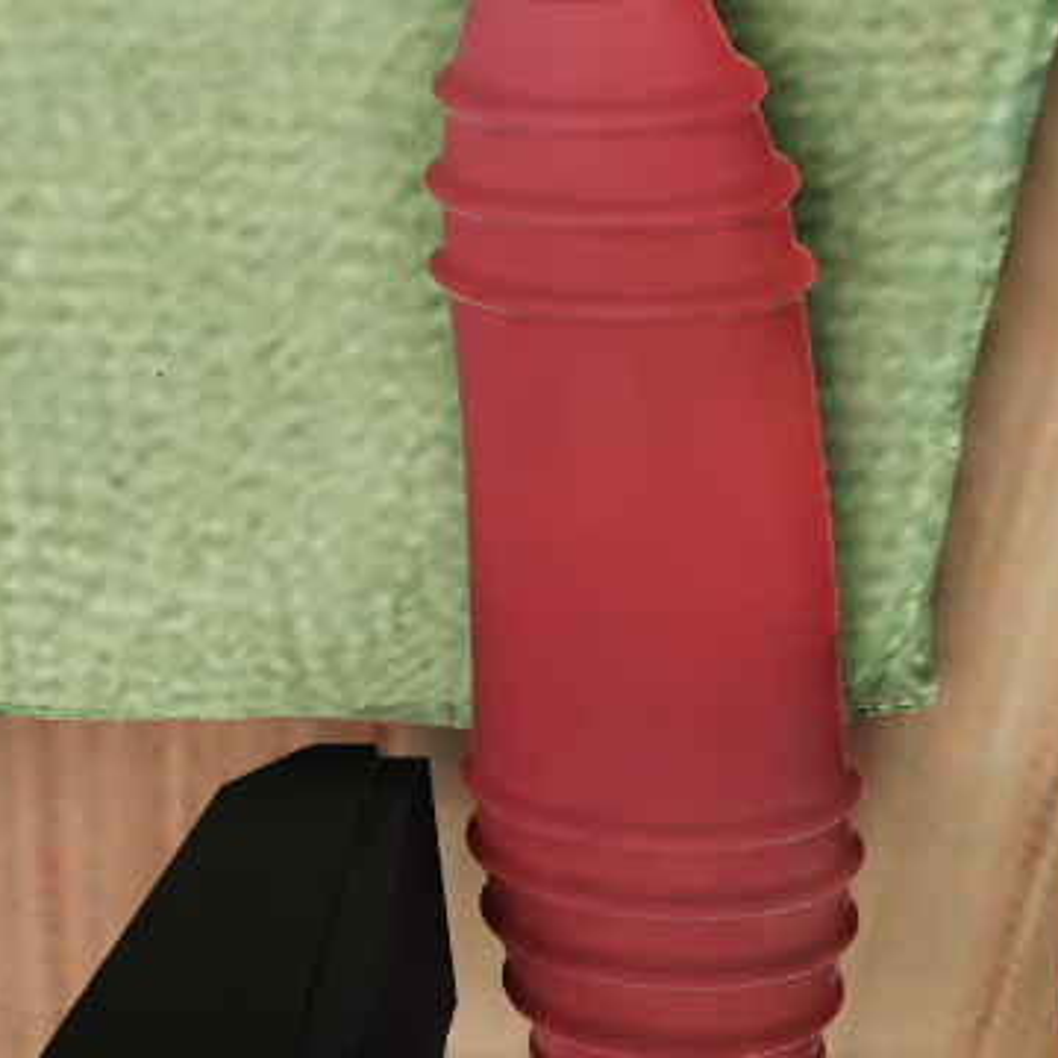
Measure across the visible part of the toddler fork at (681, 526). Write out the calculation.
Actual size ≈ 2.1 cm
Edge pixels: (467, 539), (831, 517)
Apparent size = √((831 - 467)² + (539 - 517)²) = 365 px
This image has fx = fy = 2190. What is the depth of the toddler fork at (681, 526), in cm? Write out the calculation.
Distance = focal length × actual size / apparent size = 2190 × 2.1 / 365 = 12.6 cm
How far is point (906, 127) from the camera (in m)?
0.116
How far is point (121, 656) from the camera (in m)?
0.129
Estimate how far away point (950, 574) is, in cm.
14.3
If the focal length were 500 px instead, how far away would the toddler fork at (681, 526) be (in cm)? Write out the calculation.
Distance = focal length × actual size / apparent size = 500 × 2.1 / 365 = 2.9 cm
